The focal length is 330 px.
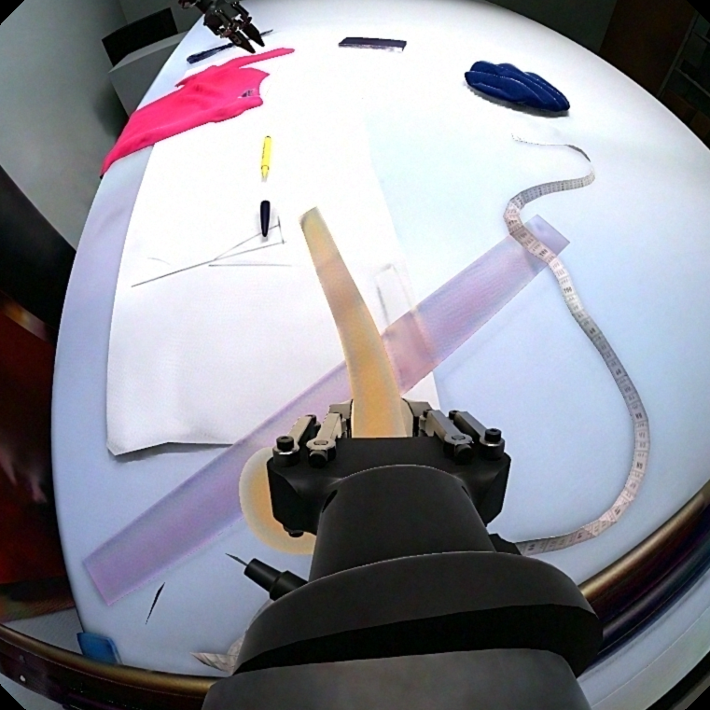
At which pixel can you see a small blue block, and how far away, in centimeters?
[110, 643], 16.9 centimeters

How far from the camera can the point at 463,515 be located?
6.8 centimetres

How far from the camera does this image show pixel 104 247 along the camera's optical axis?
341 millimetres

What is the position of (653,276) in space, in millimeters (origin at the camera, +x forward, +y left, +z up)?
(306, -392, 103)

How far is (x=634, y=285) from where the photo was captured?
30.1 cm

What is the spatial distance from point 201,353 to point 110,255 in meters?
0.222

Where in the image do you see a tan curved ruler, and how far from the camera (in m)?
(346, 298), 0.260 m

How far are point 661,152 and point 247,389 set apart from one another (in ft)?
3.216

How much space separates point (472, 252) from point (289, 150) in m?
0.276

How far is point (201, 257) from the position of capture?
31.9 cm

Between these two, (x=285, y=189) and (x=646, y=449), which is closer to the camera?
(x=646, y=449)

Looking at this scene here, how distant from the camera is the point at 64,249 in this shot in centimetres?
35.3

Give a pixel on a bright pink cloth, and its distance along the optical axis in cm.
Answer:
(226, 100), 45.7 cm

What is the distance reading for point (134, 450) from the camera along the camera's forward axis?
0.239 meters

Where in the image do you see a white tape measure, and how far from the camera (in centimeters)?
(622, 378), 25.6 centimeters

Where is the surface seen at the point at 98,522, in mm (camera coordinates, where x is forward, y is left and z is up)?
(220, 241, -158)

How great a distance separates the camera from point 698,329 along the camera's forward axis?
0.277 metres

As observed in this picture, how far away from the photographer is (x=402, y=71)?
499mm

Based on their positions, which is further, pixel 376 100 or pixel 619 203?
pixel 376 100

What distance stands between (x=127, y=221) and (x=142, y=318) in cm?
18.0

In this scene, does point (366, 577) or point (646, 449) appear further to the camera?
point (646, 449)
